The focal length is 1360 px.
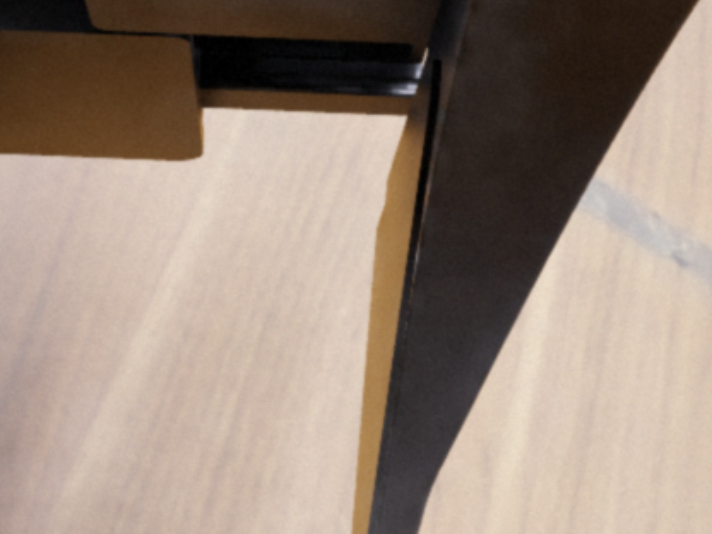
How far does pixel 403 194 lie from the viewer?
16.6cm

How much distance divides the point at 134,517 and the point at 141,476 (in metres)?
0.011

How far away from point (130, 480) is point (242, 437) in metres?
0.034

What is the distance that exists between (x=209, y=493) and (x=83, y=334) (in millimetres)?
50

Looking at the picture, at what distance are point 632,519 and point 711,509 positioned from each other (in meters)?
0.033

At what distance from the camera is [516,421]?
38.9 centimetres

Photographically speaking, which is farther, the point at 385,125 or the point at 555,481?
the point at 385,125

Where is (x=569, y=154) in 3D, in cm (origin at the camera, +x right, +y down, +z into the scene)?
(2.2, -1.2, 14.0)

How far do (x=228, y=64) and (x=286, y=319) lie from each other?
173 mm

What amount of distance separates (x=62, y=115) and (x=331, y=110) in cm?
4.1

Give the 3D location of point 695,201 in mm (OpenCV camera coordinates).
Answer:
(123, -24, 496)

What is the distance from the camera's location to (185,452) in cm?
32.8

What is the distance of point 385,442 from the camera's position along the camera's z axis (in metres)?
0.164

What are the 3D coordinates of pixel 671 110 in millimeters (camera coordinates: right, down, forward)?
(120, -60, 522)

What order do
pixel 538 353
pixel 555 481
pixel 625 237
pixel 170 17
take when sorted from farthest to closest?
pixel 625 237 → pixel 538 353 → pixel 555 481 → pixel 170 17

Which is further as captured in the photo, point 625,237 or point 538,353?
point 625,237

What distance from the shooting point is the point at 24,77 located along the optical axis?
0.585ft

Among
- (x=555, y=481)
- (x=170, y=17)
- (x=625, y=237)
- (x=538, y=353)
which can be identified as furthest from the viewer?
(x=625, y=237)

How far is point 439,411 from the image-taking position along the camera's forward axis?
16.1 centimetres

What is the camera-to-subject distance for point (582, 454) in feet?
1.296

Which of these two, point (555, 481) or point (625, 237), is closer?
point (555, 481)

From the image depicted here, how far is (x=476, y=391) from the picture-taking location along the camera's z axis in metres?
0.160

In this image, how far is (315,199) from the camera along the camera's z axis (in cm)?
39.9
